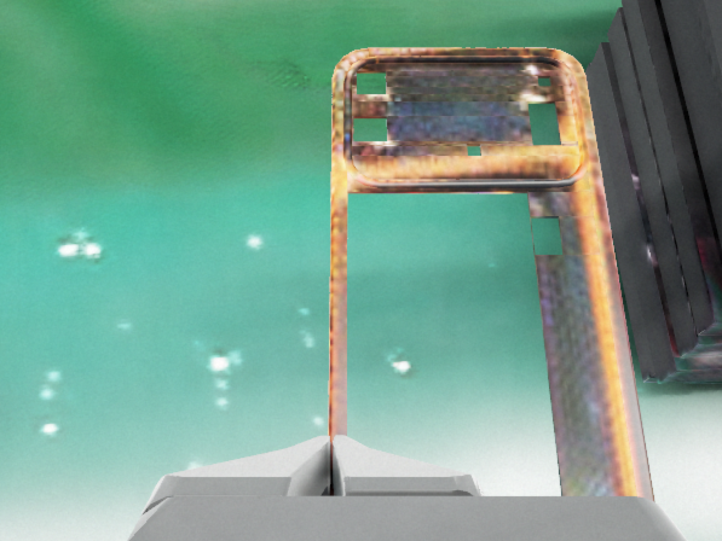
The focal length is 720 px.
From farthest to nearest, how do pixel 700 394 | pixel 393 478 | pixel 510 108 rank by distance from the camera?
1. pixel 700 394
2. pixel 510 108
3. pixel 393 478

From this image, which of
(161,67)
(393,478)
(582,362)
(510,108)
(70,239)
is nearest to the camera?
(393,478)

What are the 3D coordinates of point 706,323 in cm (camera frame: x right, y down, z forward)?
(15.3, 2.3, 31.8)

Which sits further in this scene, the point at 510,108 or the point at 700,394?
the point at 700,394

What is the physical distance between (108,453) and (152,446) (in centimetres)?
2.4

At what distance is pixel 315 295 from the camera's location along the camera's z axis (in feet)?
1.342

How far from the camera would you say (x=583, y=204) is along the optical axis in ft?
0.672

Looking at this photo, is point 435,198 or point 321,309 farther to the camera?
point 435,198

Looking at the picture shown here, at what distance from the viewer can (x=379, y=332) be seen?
400 millimetres

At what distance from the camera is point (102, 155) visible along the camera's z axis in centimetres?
44.8

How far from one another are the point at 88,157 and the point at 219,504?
398mm

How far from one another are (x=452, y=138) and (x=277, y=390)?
0.216m

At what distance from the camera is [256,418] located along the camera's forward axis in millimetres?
382

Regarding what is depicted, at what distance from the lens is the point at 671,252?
0.349m

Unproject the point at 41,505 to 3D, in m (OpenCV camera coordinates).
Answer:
(-0.163, 0.120, 0.366)

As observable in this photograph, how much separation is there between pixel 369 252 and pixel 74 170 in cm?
19.2

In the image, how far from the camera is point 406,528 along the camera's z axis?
0.298 ft

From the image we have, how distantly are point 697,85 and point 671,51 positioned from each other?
0.048 metres

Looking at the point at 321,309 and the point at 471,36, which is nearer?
the point at 321,309

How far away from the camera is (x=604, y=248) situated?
19.9 cm

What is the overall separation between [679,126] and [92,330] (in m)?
0.327

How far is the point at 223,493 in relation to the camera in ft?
0.314

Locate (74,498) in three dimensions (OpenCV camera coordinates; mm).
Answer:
(-147, 117, 367)
